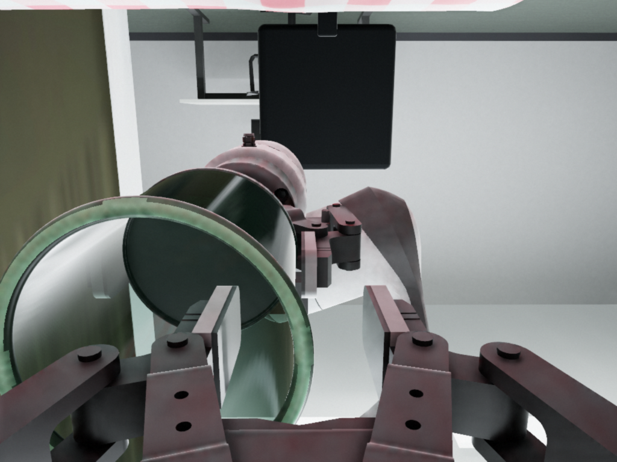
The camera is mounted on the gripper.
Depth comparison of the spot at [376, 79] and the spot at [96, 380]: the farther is the spot at [376, 79].
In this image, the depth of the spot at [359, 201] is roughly 440 mm.
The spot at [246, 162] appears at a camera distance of 309 mm.
